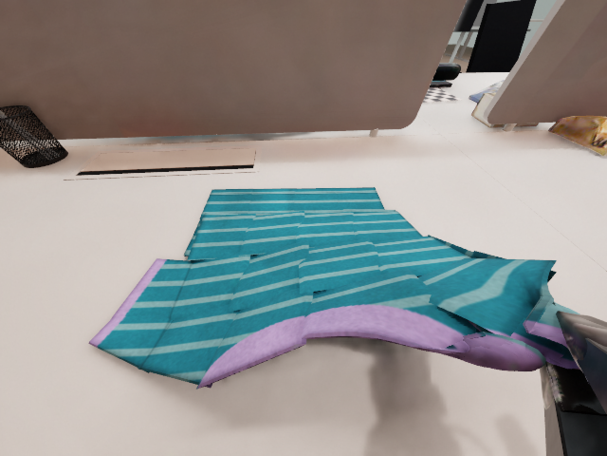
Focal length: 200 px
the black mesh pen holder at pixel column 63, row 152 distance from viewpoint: 19.2 inches
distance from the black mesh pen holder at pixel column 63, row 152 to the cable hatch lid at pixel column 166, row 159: 10.4 inches
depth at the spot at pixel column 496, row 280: 5.3 inches
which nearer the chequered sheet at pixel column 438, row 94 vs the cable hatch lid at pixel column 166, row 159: the cable hatch lid
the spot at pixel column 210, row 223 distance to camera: 12.4 inches
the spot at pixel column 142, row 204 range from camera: 14.4 inches
